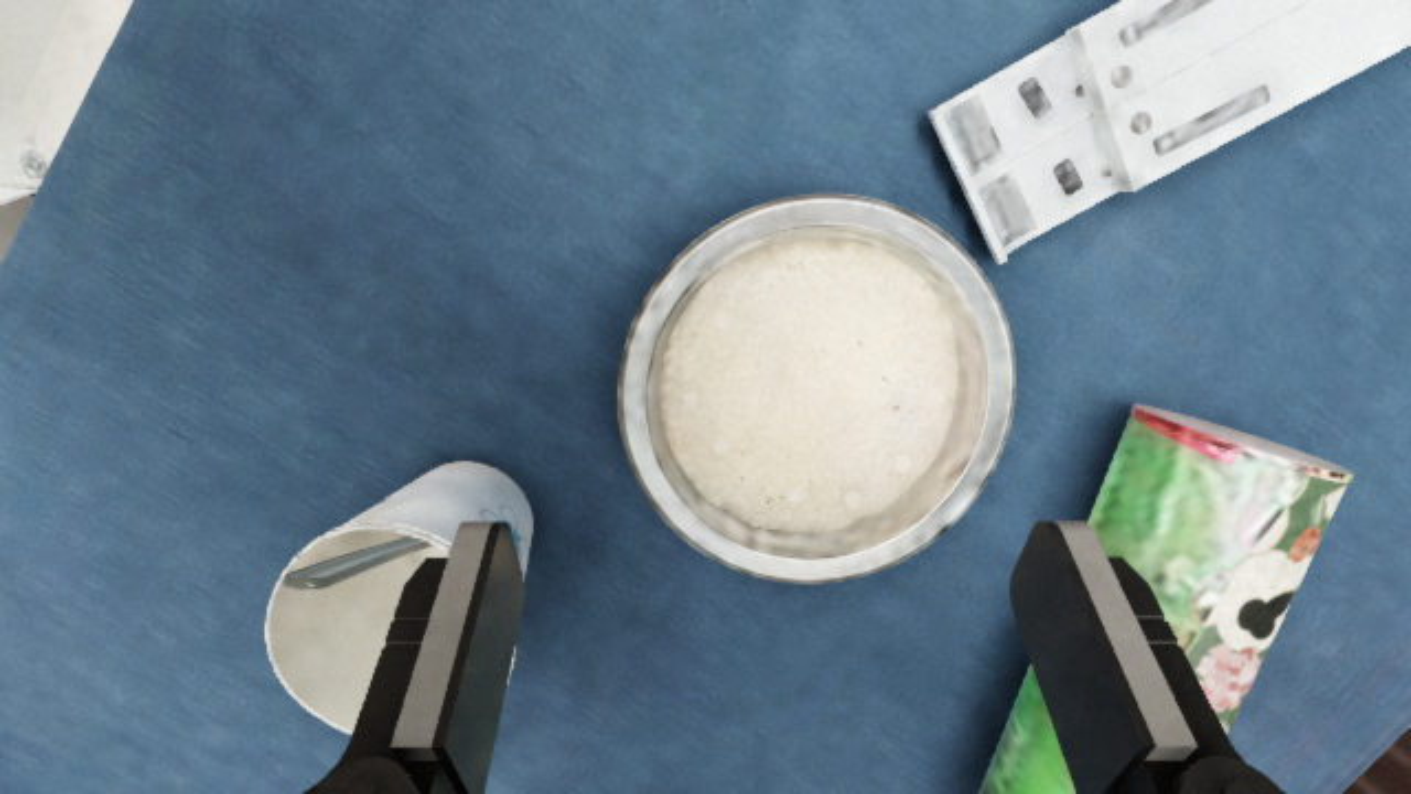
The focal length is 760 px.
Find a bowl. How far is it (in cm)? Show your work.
Pixel: (816, 254)
Endpoints: (617, 389), (1016, 389)
Size in pixels = 1016 − 617 = 399 px
True size ≈ 13.6 cm
Distance from the camera = focal length × true size ÷ size in pixels = 760 × 13.6 ÷ 399 = 25.9 cm
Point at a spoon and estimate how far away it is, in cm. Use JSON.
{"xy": [322, 576], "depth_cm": 17.0}
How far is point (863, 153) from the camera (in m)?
0.28
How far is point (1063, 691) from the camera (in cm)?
11.3
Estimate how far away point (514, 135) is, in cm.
27.3
